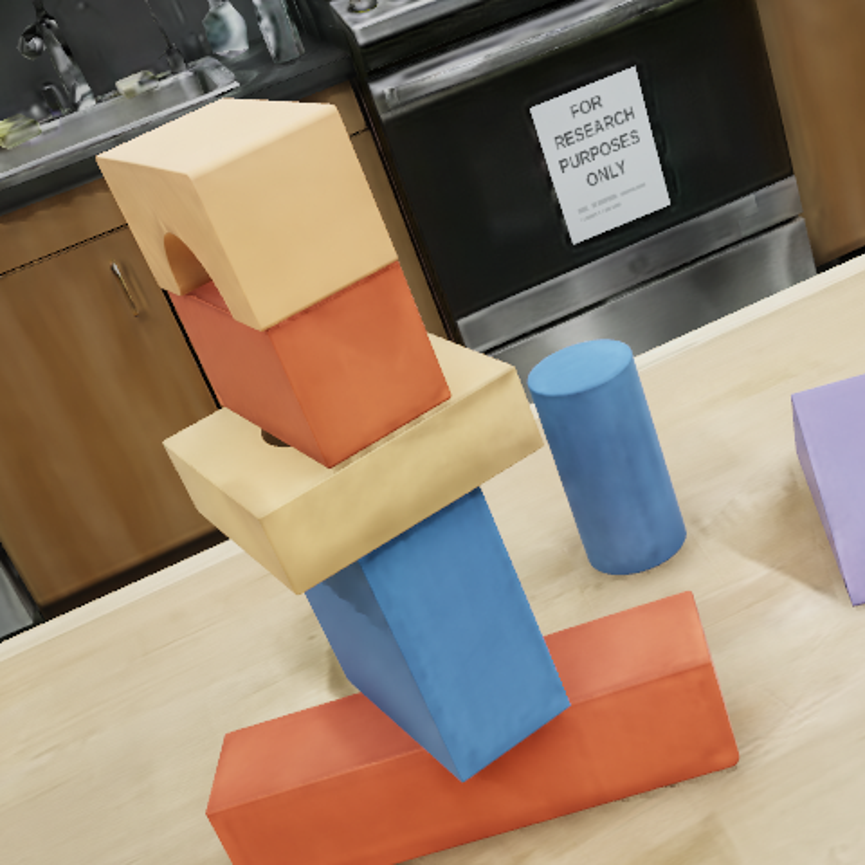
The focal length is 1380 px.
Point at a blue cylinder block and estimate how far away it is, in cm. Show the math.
Pixel: (610, 510)
Endpoints: (572, 346), (646, 570)
Size in the image = √((646 − 572)² + (570 − 346)²) = 236 px
Real size ≈ 8.5 cm
Distance from the camera = focal length × real size / size in the image = 1380 × 8.5 / 236 = 49.7 cm
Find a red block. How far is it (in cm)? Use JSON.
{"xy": [327, 382], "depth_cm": 32.0}
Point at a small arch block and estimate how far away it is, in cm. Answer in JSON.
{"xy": [190, 197], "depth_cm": 29.9}
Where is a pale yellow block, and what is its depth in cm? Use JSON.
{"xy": [359, 512], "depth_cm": 33.0}
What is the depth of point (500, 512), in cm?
57.0
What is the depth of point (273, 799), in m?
0.392
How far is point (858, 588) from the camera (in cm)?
44.7
